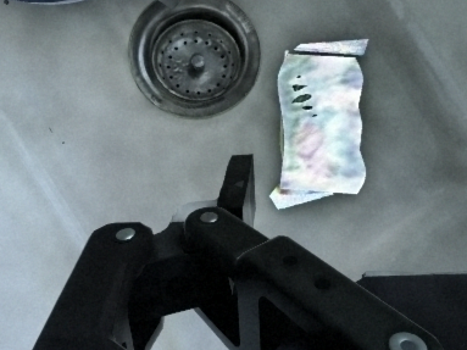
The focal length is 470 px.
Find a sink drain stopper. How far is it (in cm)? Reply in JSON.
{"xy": [194, 43], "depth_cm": 45.0}
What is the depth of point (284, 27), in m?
0.41
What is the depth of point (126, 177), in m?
0.40
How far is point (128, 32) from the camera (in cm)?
40.9
